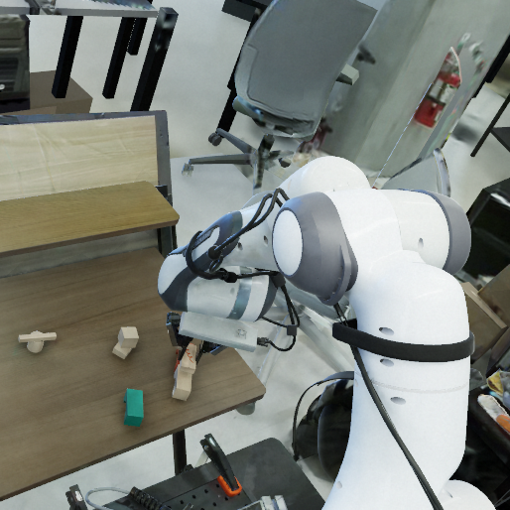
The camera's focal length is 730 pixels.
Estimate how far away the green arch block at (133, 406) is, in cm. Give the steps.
Real size ≈ 6.6 cm
Edges: (133, 388), (133, 425)
Apparent size = 425 - 388 = 37 px
Depth = focal length * real size / apparent size = 730 * 6.6 / 37 = 130.2 cm
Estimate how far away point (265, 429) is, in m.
2.317
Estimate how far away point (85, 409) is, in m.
1.314
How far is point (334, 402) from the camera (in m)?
2.298
